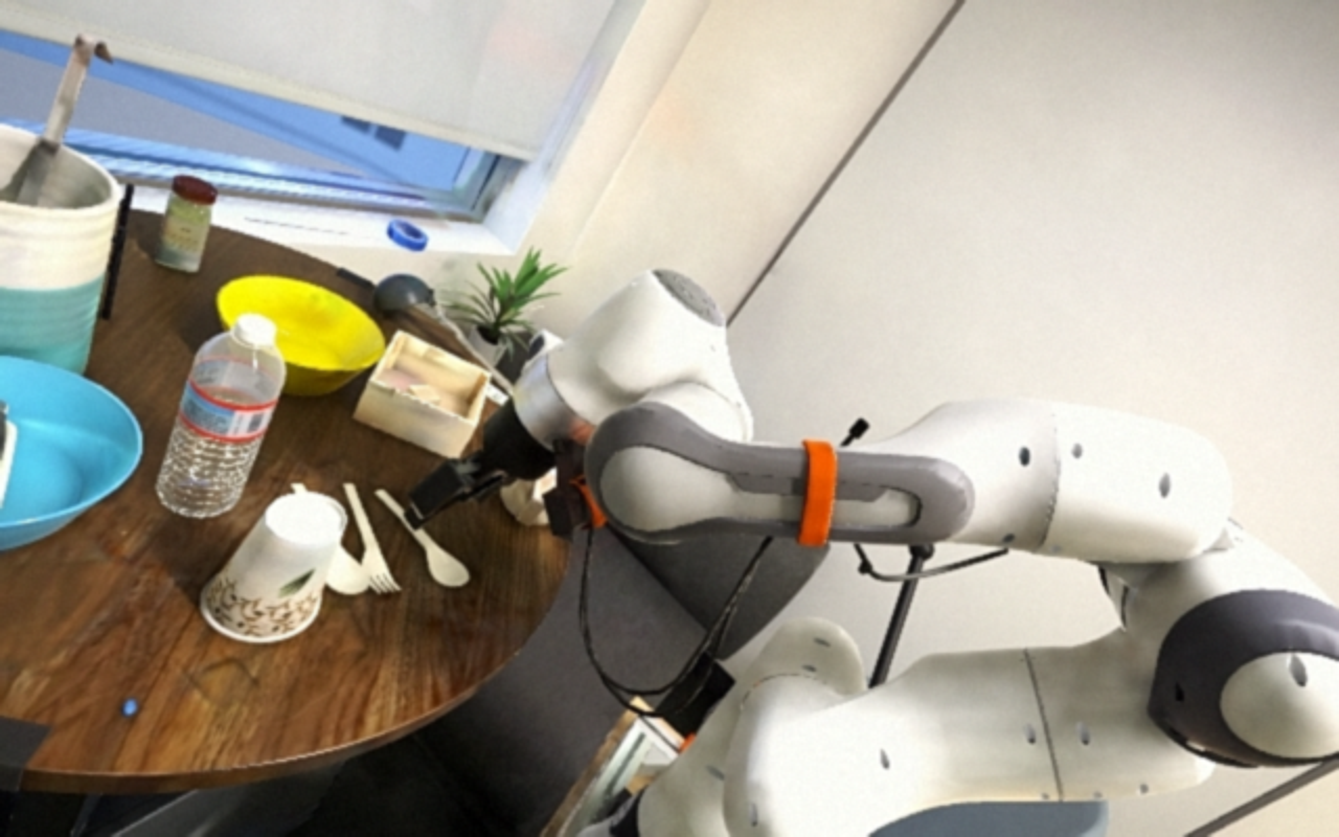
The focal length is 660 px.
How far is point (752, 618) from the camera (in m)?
1.827
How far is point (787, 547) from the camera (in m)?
1.803
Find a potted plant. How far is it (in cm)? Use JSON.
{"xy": [528, 279], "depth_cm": 178.1}
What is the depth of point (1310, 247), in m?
1.363
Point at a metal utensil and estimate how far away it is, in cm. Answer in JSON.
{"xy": [32, 178], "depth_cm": 54.4}
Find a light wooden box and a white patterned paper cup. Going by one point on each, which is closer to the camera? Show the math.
Light wooden box: pixel (450, 442), depth: about 81.0 cm
White patterned paper cup: pixel (300, 555), depth: about 49.1 cm
Compare the depths: 49.1 < 81.0
Answer: white patterned paper cup
